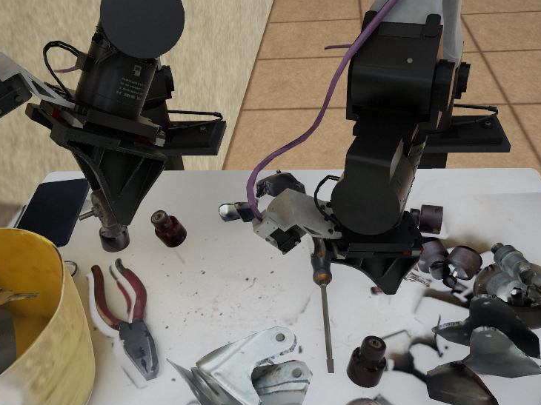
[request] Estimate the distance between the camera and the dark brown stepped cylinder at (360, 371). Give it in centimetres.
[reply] ~50.6 cm
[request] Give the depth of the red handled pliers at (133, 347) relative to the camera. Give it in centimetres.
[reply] ~56.6 cm
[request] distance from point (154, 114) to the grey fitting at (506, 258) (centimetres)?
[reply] ~56.7 cm
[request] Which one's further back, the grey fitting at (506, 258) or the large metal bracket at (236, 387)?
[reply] the grey fitting
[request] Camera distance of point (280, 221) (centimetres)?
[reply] ~52.3 cm
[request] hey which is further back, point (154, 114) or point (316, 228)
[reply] point (154, 114)
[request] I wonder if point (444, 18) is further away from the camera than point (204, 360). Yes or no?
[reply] yes
